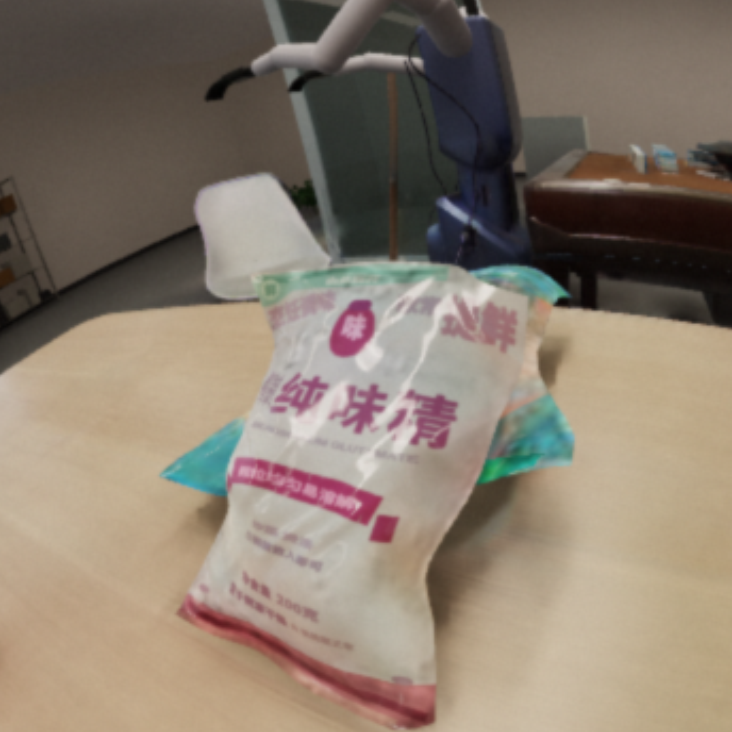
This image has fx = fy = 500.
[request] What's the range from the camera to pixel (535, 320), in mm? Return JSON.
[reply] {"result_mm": 273}
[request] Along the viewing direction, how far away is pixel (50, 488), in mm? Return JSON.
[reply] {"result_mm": 282}
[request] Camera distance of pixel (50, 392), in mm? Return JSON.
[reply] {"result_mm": 448}
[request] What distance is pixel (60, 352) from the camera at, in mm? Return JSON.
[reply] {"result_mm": 576}
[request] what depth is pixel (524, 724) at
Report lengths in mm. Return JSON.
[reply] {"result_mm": 120}
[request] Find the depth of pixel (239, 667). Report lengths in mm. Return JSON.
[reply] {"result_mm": 152}
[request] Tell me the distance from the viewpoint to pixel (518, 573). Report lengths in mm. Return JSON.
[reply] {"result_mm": 175}
